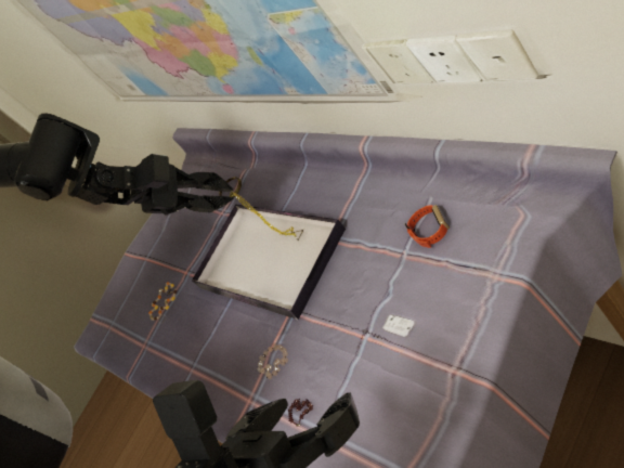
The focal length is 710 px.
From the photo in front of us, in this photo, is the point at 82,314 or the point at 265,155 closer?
the point at 265,155

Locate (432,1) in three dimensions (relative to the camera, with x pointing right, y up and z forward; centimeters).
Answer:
(15.6, 30.2, 92.7)

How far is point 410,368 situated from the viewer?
3.462ft

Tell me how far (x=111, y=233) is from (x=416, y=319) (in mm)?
1939

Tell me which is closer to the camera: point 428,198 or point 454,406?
point 454,406

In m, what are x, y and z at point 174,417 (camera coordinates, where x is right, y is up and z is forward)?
(-0.129, -0.173, 0.658)

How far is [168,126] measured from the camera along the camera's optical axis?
6.179ft

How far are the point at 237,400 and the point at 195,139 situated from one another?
76.2cm

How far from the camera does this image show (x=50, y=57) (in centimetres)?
188.5

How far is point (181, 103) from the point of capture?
1.689m

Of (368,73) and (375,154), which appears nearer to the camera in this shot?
(368,73)

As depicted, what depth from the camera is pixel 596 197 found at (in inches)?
41.19

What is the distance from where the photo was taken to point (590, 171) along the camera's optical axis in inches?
40.26

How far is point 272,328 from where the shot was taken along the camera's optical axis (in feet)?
4.185

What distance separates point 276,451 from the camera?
70.2 centimetres

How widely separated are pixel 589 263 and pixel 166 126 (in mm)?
1180

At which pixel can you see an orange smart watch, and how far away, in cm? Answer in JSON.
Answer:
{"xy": [425, 211], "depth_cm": 119.4}

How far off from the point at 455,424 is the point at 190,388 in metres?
0.449

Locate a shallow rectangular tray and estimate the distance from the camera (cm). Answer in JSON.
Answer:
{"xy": [237, 273], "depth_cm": 141.9}

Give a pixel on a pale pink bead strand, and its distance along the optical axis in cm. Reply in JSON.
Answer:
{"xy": [267, 367], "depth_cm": 121.7}
